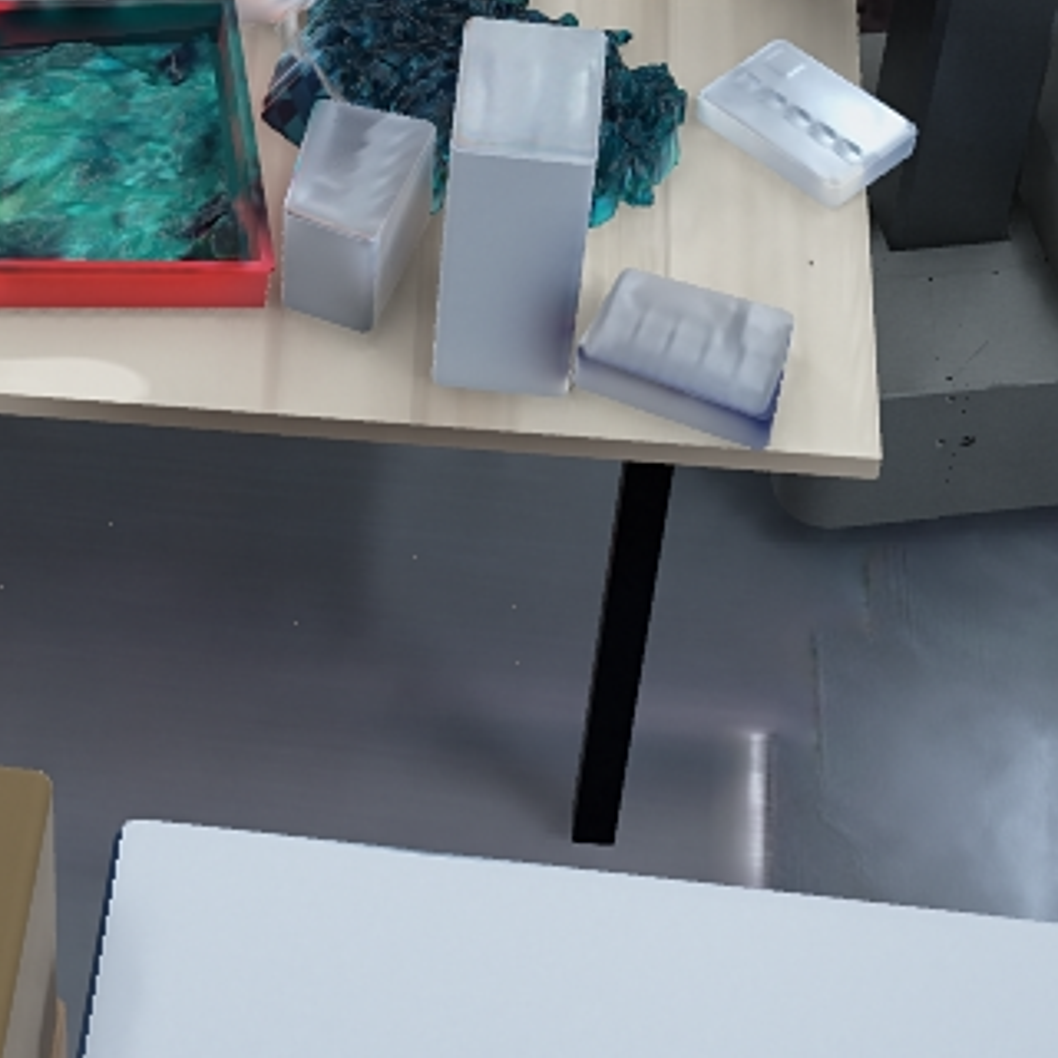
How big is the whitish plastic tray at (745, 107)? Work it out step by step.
True size ~ 15.6 cm
Opposite edges: (730, 73), (882, 174)
Size in pixels = sqrt((882 - 730)**2 + (174 - 73)**2) = 182 px
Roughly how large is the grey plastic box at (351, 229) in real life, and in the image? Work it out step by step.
True size ~ 17.5 cm
Opposite edges: (325, 320), (385, 112)
Size in pixels = sqrt((385 - 325)**2 + (320 - 112)**2) = 216 px
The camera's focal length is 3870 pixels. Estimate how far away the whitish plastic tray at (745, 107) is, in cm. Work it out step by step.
Depth = focal length * true size / size in pixels = 3870 * 15.6 / 182 = 331.7 cm
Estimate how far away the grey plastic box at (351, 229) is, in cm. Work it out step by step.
Depth = focal length * true size / size in pixels = 3870 * 17.5 / 216 = 313.5 cm
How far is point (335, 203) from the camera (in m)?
3.024
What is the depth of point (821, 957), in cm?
204.0
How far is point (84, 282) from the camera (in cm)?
306.3
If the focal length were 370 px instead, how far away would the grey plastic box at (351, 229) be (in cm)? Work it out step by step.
Depth = focal length * true size / size in pixels = 370 * 17.5 / 216 = 30.0 cm
